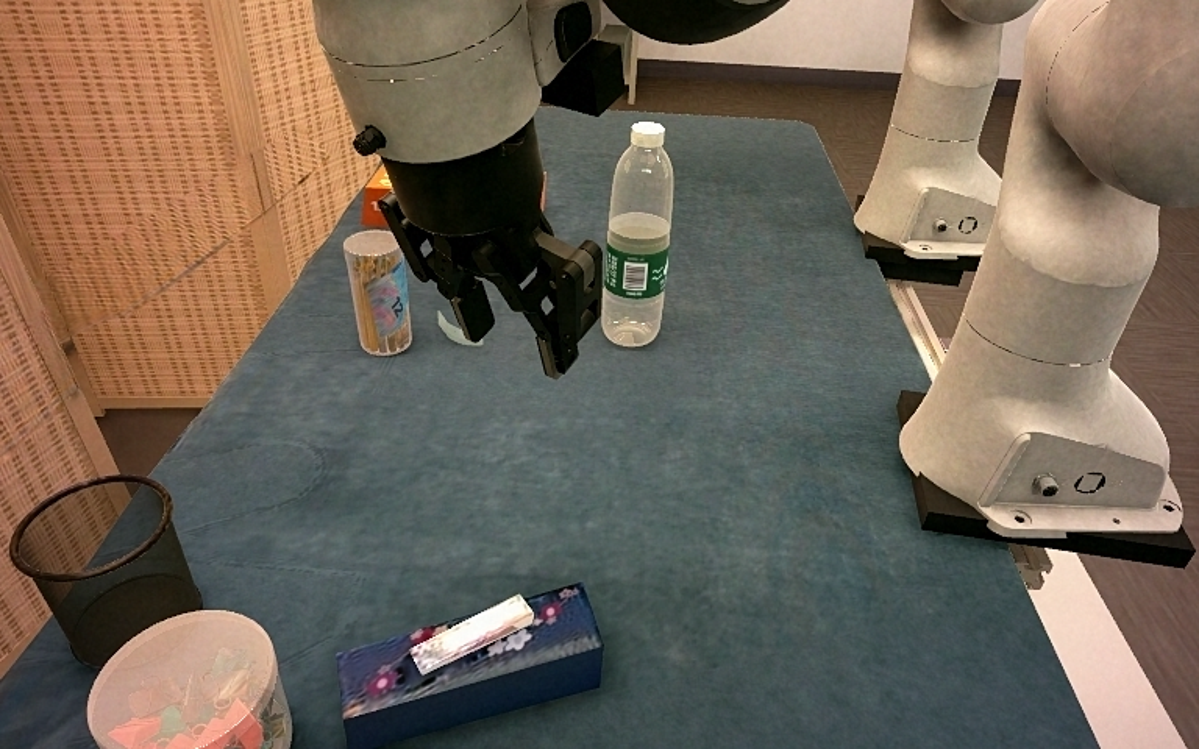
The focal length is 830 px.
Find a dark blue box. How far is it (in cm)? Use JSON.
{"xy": [526, 676], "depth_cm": 51.8}
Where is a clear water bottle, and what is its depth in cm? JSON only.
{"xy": [645, 178], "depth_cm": 77.3}
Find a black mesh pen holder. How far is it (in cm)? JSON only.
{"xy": [124, 589], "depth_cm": 50.7}
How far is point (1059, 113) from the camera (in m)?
0.531
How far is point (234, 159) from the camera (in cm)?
159.5
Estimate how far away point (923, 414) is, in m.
0.714
